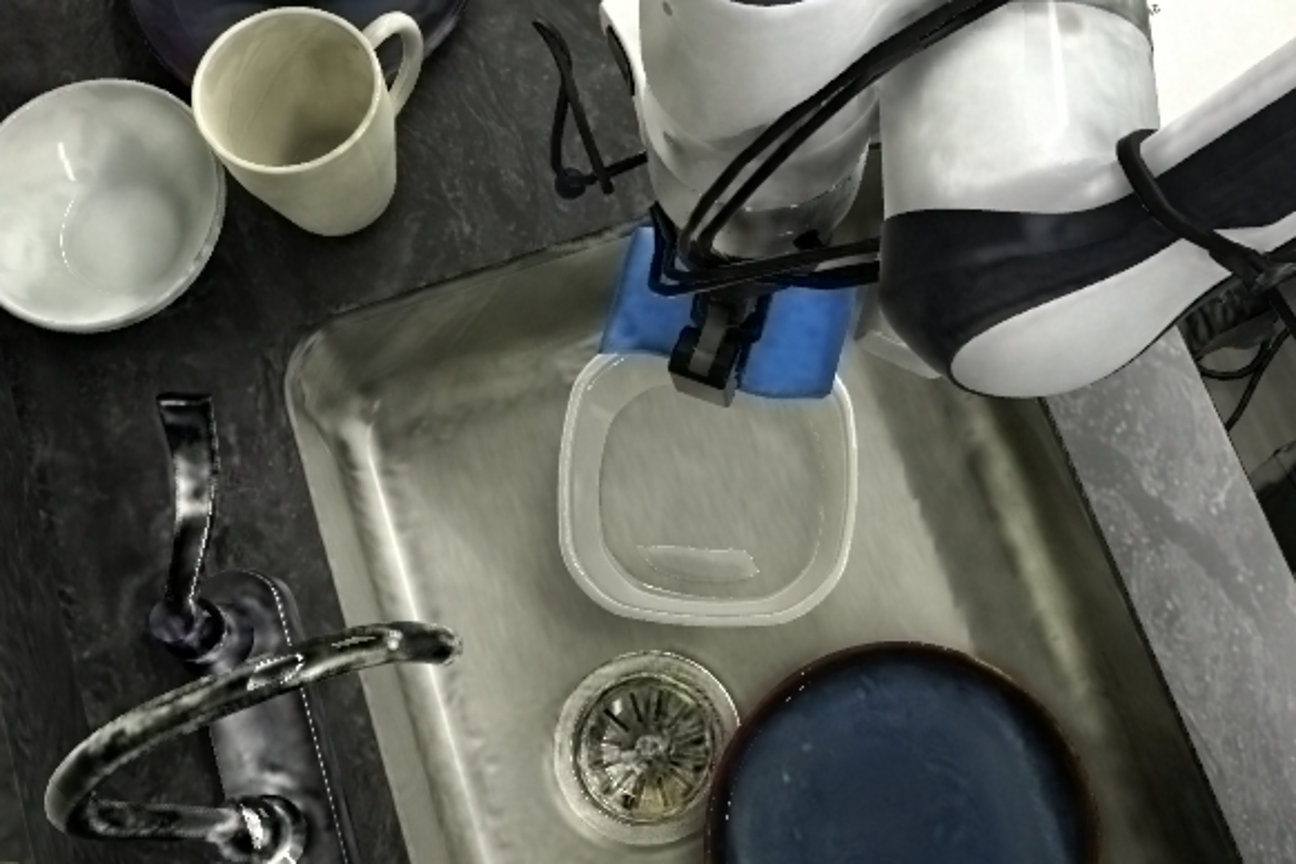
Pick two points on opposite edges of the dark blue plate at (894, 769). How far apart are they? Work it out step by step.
Physical size ≈ 22.5 cm
Edges: (704, 849), (1101, 849)
Size in the image = 1101 − 704 = 397 px
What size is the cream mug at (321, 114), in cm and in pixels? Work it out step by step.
Physical size ≈ 9.9 cm
Edges: (191, 86), (393, 130)
Size in the image = √((393 − 191)² + (130 − 86)²) = 207 px
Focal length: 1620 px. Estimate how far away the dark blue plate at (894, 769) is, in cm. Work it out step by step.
Distance = focal length × physical size / size in the image = 1620 × 22.5 / 397 = 91.8 cm
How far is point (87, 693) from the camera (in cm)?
82.3
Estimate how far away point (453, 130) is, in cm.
92.7
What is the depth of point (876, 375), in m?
1.02
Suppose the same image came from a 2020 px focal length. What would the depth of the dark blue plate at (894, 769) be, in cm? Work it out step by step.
Distance = focal length × physical size / size in the image = 2020 × 22.5 / 397 = 114.5 cm
